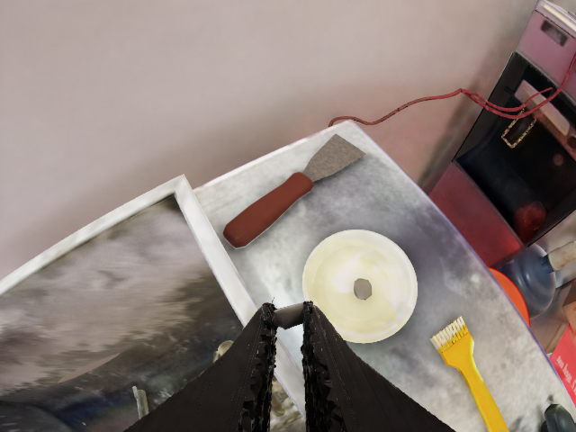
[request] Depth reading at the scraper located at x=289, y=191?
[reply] Close to 23.2 cm.
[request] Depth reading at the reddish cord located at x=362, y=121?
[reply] Close to 35.6 cm.
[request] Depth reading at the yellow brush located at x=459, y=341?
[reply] Close to 17.7 cm.
